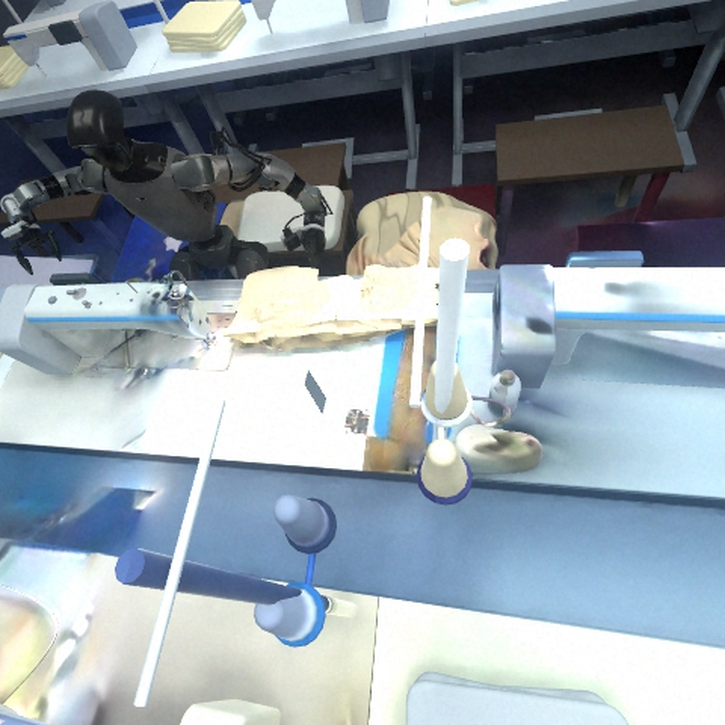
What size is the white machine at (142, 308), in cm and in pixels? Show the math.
True size: about 45.3 cm
Endpoints: (28, 301), (206, 312)
Size in the image = sqrt((206 - 28)^2 + (312 - 301)^2) = 178 px
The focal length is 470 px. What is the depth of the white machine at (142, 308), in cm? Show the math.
Depth = focal length * true size / size in the image = 470 * 45.3 / 178 = 119.6 cm
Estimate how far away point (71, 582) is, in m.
1.028
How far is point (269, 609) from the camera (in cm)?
53.7
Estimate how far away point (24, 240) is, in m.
1.260
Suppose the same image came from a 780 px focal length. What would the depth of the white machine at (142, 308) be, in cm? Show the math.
Depth = focal length * true size / size in the image = 780 * 45.3 / 178 = 198.5 cm
